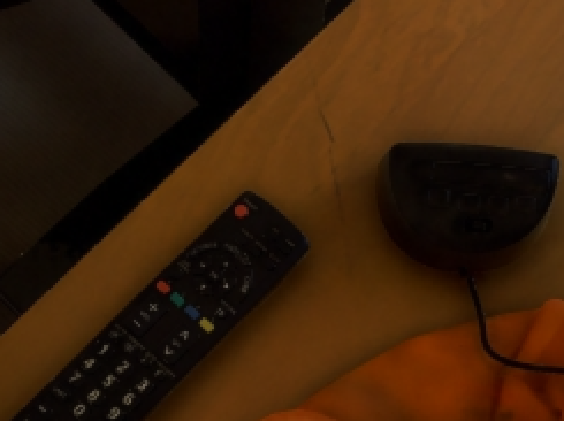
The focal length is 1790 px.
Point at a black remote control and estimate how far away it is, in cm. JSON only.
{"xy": [189, 302], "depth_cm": 96.8}
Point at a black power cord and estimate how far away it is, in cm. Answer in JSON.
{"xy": [479, 314], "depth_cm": 99.5}
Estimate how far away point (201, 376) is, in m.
0.974
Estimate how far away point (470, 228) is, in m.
0.992
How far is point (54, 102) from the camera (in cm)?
185.7
